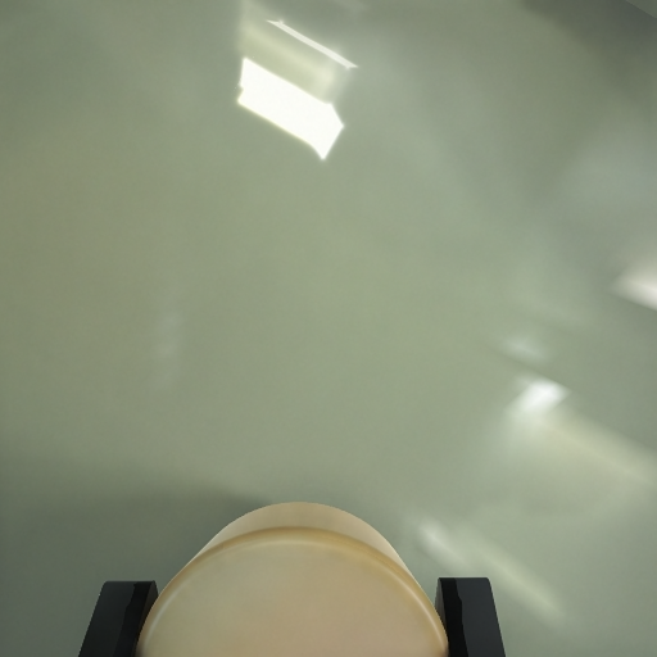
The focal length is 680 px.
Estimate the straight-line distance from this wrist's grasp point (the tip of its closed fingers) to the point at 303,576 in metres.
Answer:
0.022

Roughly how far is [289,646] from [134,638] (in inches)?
0.85

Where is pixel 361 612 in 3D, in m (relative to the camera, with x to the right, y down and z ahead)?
(0.004, 0.038, 0.092)

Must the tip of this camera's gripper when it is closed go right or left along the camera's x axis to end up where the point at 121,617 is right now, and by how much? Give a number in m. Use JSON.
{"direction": "left", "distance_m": 0.025}

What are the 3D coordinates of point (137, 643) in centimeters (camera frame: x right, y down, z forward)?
(-2.6, 4.3, 9.4)

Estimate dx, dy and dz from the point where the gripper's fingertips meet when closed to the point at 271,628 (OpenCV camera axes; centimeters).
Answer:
(-0.3, -0.5, -1.9)

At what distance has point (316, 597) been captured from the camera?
92 mm

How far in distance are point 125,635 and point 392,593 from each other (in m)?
0.037

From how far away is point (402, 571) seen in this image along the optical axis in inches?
3.65

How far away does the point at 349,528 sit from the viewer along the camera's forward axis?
100 millimetres

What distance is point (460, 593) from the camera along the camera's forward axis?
100 millimetres

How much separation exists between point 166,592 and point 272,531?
17 millimetres

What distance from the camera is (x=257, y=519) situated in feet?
0.336

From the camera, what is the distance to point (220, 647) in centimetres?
9.2

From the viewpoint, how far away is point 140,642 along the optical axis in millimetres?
93

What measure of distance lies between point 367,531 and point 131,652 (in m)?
0.037

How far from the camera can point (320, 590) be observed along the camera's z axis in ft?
0.300

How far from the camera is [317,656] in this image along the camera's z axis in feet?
0.302

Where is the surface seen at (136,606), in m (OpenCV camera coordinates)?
(-0.028, 0.040, 0.098)
